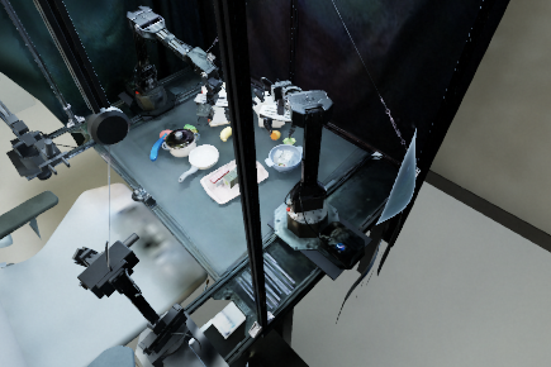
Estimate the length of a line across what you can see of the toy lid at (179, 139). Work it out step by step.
Real size: about 11.2 cm
Endpoints: (164, 139), (193, 139)
Size in pixels = 193 - 164 = 29 px
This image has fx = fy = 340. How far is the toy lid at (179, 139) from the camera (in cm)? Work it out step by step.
Distance from the camera = focal length * real size / size in pixels = 340 * 11.2 / 29 = 131.3 cm
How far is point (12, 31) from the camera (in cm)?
120.2
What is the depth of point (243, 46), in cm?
31.8
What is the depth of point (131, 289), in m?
0.657
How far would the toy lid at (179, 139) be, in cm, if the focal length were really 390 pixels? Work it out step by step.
Distance from the camera = focal length * real size / size in pixels = 390 * 11.2 / 29 = 150.6 cm
